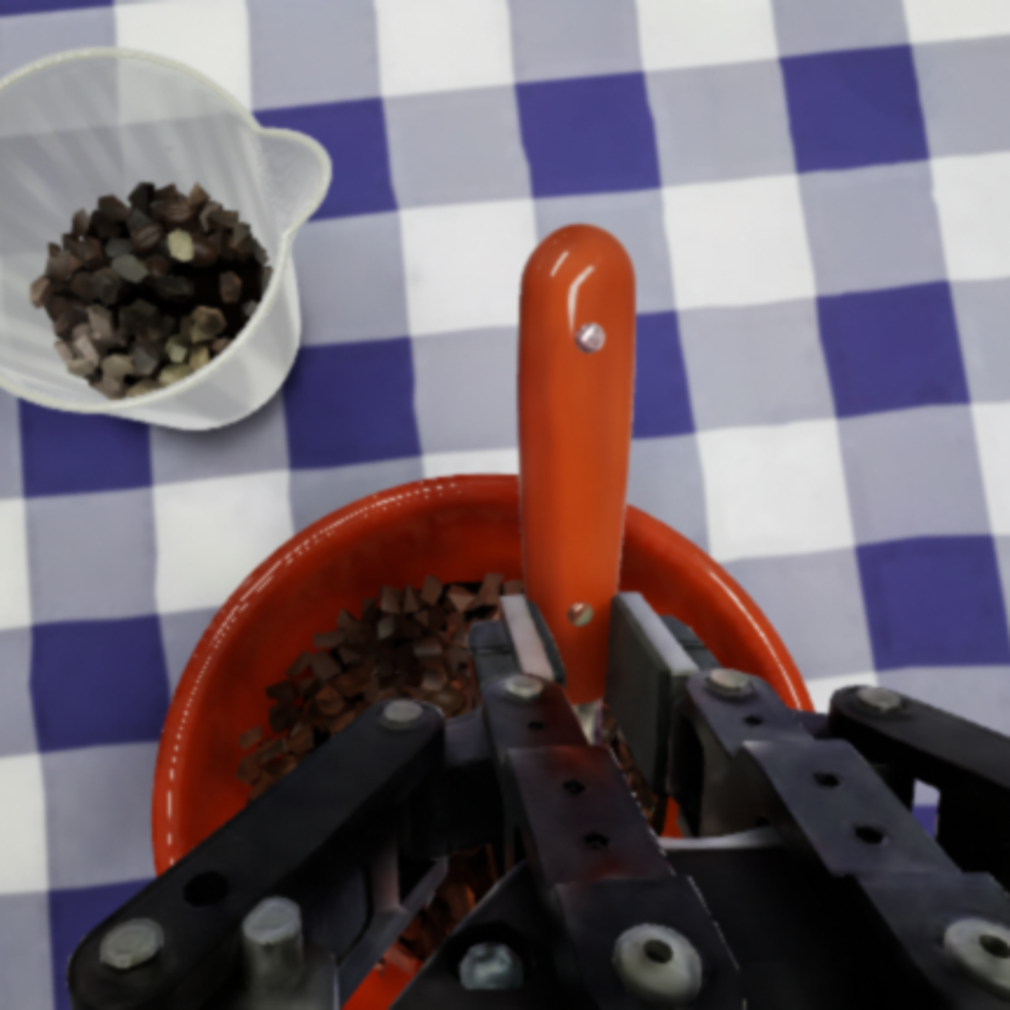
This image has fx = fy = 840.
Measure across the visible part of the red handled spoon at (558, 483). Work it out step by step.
Real size ≈ 2.0 cm
Edge pixels: (519, 483), (628, 483)
Apparent size = 628 − 519 = 109 px
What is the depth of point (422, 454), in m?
0.27
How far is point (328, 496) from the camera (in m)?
0.27
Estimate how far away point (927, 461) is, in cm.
26.2
